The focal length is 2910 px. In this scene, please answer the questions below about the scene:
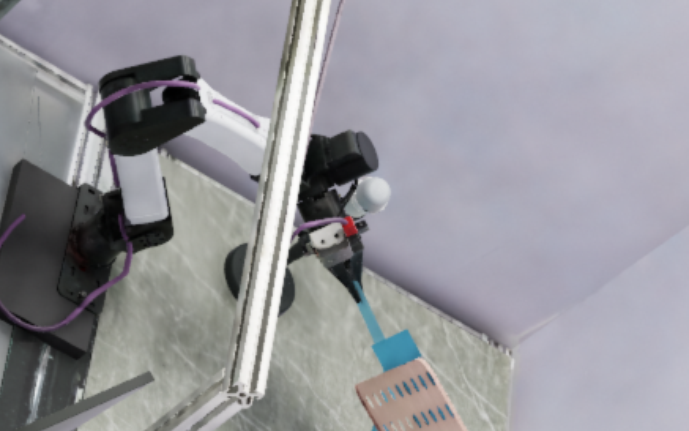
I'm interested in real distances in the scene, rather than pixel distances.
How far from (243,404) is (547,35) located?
1396mm

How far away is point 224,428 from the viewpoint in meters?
3.96

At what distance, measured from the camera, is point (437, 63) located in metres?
4.02

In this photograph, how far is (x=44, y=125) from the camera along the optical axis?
4026mm

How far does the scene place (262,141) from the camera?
3.72 meters

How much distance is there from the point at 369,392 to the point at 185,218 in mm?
524

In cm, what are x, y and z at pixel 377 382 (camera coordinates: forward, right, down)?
(365.3, 4.2, 21.0)

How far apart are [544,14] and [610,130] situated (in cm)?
24.0

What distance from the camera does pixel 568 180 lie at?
4175 millimetres

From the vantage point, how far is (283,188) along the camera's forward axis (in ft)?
9.30

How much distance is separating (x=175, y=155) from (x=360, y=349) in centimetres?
38.7

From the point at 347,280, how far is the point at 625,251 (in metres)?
0.58

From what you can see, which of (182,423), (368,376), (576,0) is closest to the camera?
(182,423)

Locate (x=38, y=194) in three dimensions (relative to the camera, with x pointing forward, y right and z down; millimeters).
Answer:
(3919, -411, -27)

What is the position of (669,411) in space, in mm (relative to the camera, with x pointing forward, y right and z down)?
(4039, 452, 272)

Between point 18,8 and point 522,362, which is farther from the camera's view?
point 522,362

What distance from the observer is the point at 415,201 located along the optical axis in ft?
13.91

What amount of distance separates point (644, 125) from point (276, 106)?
1264 millimetres

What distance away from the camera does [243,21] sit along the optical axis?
4.00 m

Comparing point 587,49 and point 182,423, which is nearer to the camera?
point 182,423

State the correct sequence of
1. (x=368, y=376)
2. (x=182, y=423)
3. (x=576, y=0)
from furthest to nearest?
(x=368, y=376) > (x=576, y=0) > (x=182, y=423)

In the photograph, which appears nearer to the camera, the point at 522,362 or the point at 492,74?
the point at 492,74

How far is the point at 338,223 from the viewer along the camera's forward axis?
377.7cm
